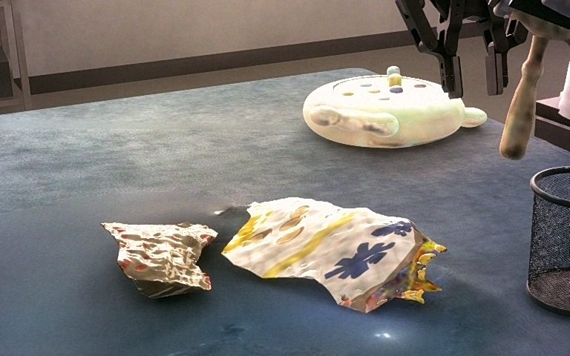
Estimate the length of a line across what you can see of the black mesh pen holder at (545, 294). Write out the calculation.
True size ≈ 11.6 cm
Edges: (548, 169), (548, 310)
Apparent size = 310 − 169 = 141 px
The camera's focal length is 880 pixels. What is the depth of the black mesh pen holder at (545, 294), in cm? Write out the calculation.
Depth = focal length × true size / apparent size = 880 × 11.6 / 141 = 72.4 cm
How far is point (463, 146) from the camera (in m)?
1.102
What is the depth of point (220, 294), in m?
0.749
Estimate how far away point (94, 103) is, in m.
1.332
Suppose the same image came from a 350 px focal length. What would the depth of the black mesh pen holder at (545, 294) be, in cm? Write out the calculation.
Depth = focal length × true size / apparent size = 350 × 11.6 / 141 = 28.8 cm
